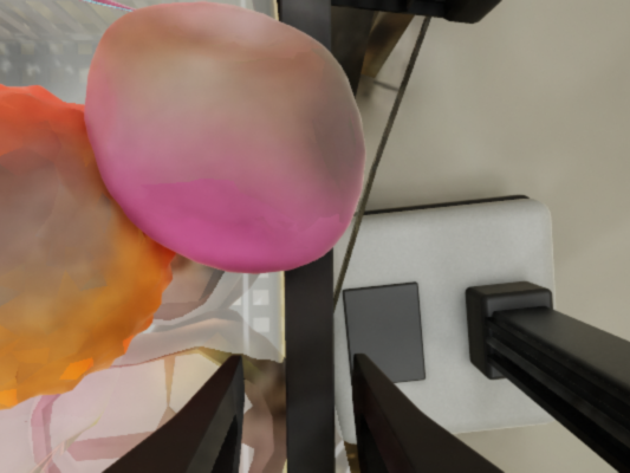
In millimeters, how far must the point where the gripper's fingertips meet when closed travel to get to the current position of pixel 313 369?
22

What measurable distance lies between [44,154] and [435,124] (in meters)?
1.044

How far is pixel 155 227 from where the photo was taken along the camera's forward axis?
73mm

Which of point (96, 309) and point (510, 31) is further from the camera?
point (510, 31)

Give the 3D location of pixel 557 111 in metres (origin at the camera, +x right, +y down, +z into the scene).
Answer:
(0.580, -0.299, 1.032)

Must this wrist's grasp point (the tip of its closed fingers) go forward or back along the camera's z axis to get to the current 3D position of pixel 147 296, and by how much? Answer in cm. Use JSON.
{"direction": "back", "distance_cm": 3.4}

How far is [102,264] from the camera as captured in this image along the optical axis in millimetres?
67

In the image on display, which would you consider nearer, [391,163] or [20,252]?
[20,252]

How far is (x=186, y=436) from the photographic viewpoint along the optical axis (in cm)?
7.0

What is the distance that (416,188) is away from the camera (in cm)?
103.2

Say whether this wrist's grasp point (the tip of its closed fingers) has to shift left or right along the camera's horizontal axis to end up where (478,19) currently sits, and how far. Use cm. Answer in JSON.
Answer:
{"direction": "right", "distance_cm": 9.8}

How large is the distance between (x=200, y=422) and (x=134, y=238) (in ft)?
0.114

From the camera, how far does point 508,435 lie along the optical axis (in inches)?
43.10

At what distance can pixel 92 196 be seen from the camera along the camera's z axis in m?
0.068

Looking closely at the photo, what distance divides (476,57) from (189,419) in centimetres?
111.8

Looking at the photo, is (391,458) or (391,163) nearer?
(391,458)

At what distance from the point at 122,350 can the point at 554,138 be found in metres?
1.165

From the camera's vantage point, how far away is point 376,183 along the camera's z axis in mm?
1026

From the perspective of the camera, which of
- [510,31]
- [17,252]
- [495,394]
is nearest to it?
[17,252]

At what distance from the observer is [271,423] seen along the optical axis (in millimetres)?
130

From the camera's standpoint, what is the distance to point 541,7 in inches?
39.75

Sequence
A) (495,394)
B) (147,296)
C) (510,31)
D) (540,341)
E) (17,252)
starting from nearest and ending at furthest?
(17,252) → (147,296) → (540,341) → (495,394) → (510,31)

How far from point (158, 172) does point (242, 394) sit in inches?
2.78

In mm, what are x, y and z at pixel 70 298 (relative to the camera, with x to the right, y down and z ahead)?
(-38, 10, 65)

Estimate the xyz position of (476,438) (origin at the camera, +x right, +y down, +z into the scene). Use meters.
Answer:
(0.413, 0.514, 1.091)

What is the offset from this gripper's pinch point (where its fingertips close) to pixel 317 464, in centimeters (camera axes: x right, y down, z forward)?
(0.5, 1.4, -1.9)

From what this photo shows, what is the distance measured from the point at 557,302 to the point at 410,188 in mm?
466
